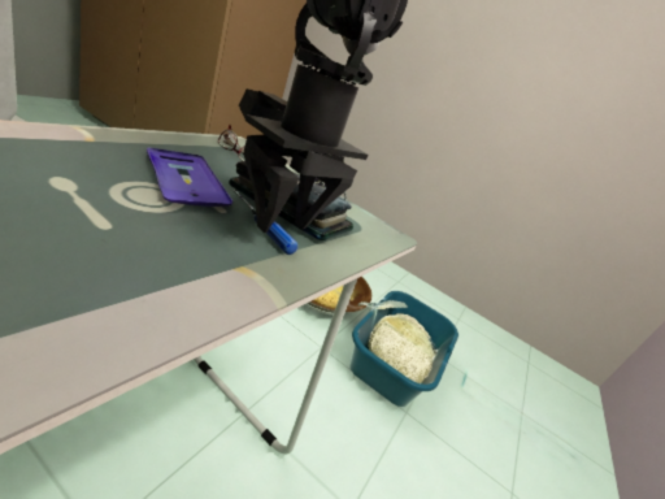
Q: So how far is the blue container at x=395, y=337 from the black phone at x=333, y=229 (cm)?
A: 74 centimetres
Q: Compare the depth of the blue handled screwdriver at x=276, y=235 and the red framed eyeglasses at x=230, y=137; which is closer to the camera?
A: The blue handled screwdriver
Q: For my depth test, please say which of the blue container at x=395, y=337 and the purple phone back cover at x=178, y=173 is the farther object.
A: The blue container
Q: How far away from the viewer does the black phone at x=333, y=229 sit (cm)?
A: 43 centimetres
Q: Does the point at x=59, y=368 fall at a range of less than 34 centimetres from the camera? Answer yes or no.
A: Yes
